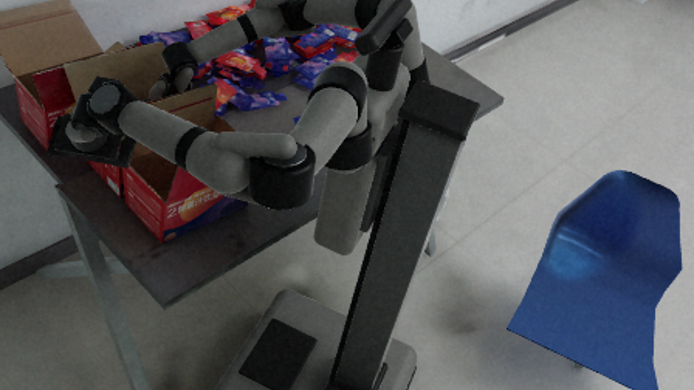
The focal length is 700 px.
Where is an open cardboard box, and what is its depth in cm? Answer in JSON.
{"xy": [59, 27], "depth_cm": 171.4}
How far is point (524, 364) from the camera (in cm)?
232.7
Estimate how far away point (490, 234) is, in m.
2.75
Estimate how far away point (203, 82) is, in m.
1.93
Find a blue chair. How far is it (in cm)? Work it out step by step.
Position in the image: (587, 285)
Edges: (583, 366), (661, 185)
Size in the image = √((661 − 583)² + (366 − 185)²) = 197 px
Real size ≈ 63.1 cm
Depth = focal length × real size ÷ size in the image = 700 × 63.1 ÷ 197 = 224.2 cm
